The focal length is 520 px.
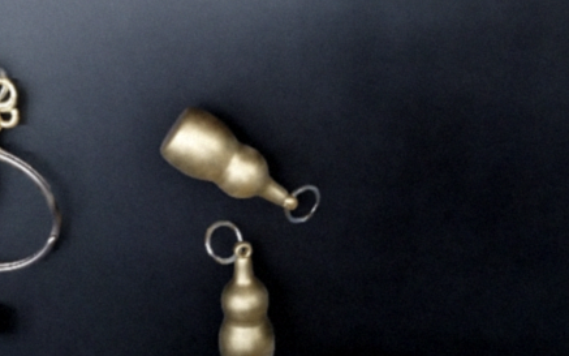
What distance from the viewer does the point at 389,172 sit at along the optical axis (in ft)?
0.332

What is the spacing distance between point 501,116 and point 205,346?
0.078 metres

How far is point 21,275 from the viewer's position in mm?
106

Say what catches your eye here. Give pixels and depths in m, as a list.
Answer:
- brass gourd charm (185, 142): 0.085 m

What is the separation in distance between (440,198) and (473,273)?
2.0cm

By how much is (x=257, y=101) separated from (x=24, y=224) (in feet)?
0.173

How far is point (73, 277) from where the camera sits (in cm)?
10.7

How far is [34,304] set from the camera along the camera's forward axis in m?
0.109

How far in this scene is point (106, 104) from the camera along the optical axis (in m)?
0.094

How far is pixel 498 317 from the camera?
0.377 ft

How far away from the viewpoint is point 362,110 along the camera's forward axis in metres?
0.096

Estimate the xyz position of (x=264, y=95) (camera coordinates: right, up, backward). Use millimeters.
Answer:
(-4, 15, -94)

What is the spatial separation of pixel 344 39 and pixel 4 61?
0.060 metres

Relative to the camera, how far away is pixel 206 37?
90 millimetres

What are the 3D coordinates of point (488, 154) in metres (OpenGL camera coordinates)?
(0.040, 0.005, -0.101)
